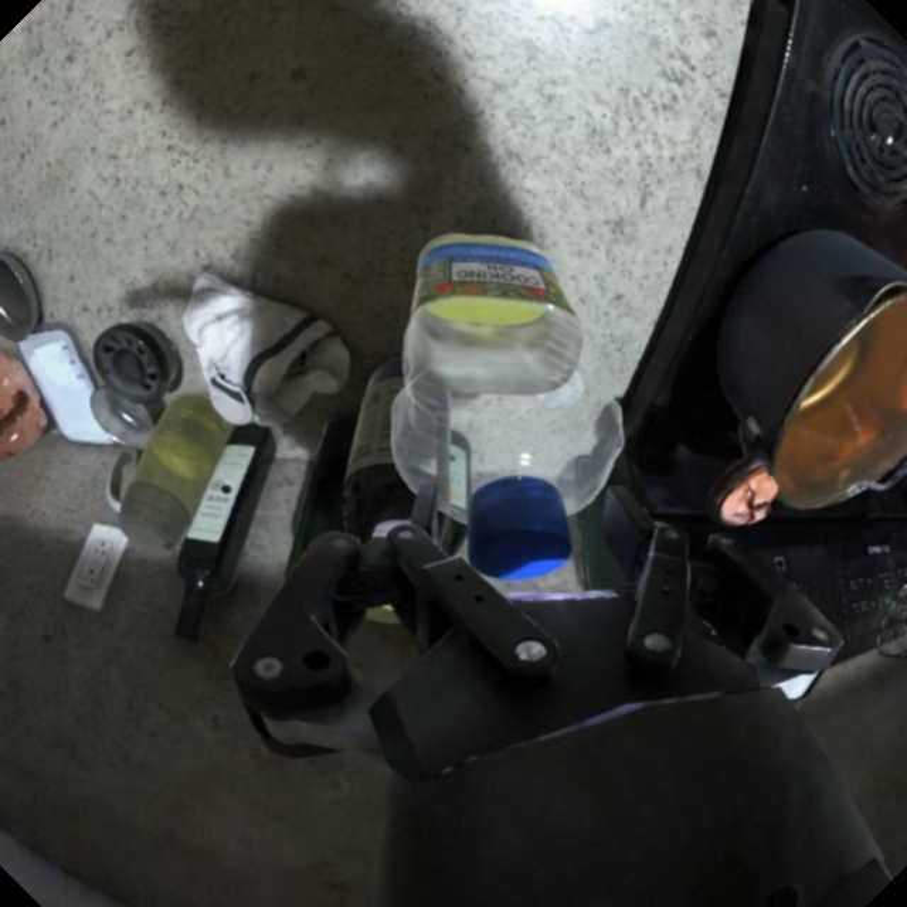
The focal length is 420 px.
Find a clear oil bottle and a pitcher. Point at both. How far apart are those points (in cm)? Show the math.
Clear oil bottle: at (512, 346), depth ≈ 20.8 cm
Pitcher: at (196, 457), depth ≈ 41.1 cm
Gap across the image ≈ 32.2 cm
Depth gap = 41.1 - 20.8 = 20.3 cm
Distance = √(gap across the image² + depth gap²) = √(32.2² + 20.3²) = 38.1 cm
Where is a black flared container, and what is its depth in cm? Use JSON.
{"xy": [152, 355], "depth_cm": 33.7}
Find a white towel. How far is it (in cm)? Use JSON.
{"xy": [251, 346], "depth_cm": 34.3}
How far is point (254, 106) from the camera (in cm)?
22.8
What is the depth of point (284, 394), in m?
0.376
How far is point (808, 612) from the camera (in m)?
0.076
